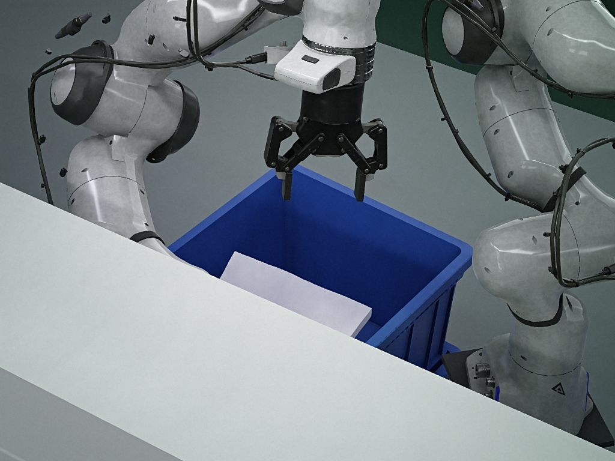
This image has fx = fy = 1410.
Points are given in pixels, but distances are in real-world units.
Question: What is the Euclidean distance between the spot at pixel column 290, row 276 and the spot at pixel column 559, row 126?
Answer: 2.8 feet

Question: How far from the camera would you say the spot at pixel column 251, row 398 is?
Answer: 4.6 feet

Question: How far into the scene is the spot at pixel column 600, row 81, counting from the camera?
Answer: 6.0 feet

